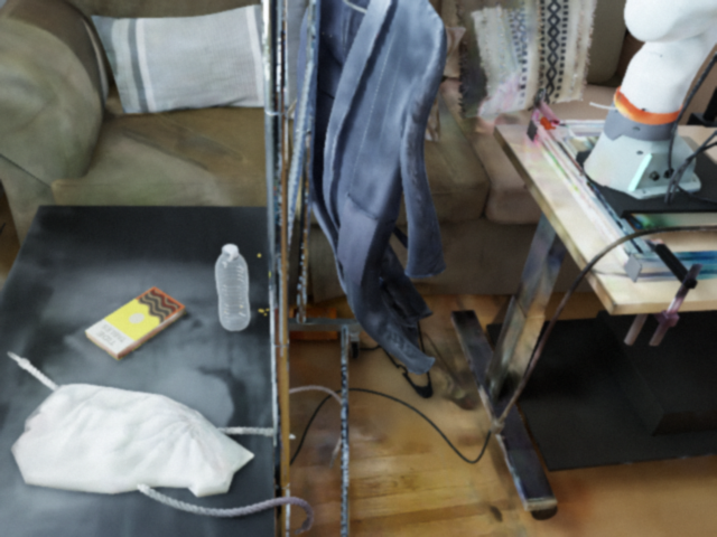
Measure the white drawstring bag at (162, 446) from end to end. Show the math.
Physical size ≈ 38.0 cm
Endpoints: (24, 431), (253, 456)
Size in pixels = √((253 − 24)² + (456 − 431)²) = 230 px
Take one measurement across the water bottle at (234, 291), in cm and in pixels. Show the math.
Physical size ≈ 5.7 cm
Endpoints: (218, 293), (248, 291)
Size in pixels = √((248 − 218)² + (293 − 291)²) = 30 px
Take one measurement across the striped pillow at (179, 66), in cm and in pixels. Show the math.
Physical size ≈ 27.1 cm
Endpoints: (176, 18), (183, 109)
Size in pixels = √((183 − 176)² + (109 − 18)²) = 91 px
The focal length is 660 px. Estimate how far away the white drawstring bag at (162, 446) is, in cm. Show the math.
Distance from the camera = focal length × physical size ÷ size in pixels = 660 × 38.0 ÷ 230 = 109.0 cm
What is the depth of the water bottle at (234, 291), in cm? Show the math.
Distance from the camera = focal length × physical size ÷ size in pixels = 660 × 5.7 ÷ 30 = 125.4 cm
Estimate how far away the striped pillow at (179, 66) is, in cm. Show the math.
Distance from the camera = focal length × physical size ÷ size in pixels = 660 × 27.1 ÷ 91 = 196.5 cm
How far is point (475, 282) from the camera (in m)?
2.12
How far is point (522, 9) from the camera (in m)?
2.09
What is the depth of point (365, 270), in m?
1.43
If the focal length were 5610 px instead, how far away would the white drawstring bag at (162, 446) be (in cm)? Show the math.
Distance from the camera = focal length × physical size ÷ size in pixels = 5610 × 38.0 ÷ 230 = 926.9 cm
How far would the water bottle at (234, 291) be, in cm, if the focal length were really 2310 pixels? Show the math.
Distance from the camera = focal length × physical size ÷ size in pixels = 2310 × 5.7 ÷ 30 = 438.9 cm
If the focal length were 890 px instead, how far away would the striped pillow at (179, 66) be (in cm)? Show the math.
Distance from the camera = focal length × physical size ÷ size in pixels = 890 × 27.1 ÷ 91 = 265.0 cm
